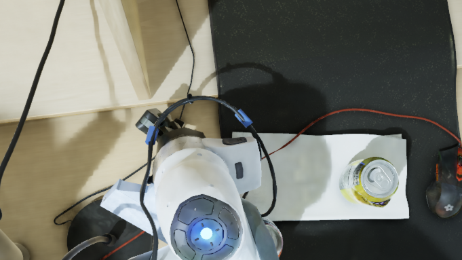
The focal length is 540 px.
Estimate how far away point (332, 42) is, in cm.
87.1
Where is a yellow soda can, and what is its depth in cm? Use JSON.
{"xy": [370, 188], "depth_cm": 76.1}
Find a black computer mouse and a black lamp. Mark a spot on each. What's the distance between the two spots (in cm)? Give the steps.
Black computer mouse: pixel (448, 206), depth ~ 87.2 cm
Black lamp: pixel (100, 234), depth ~ 79.2 cm
Offset in the image plane ~ 53.6 cm
Depth offset = 87.2 - 79.2 = 8.0 cm
Total distance = sqrt(offset in the image plane**2 + depth offset**2) = sqrt(53.6**2 + 8.0**2) = 54.2 cm
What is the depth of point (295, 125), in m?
0.87
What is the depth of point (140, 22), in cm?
83.3
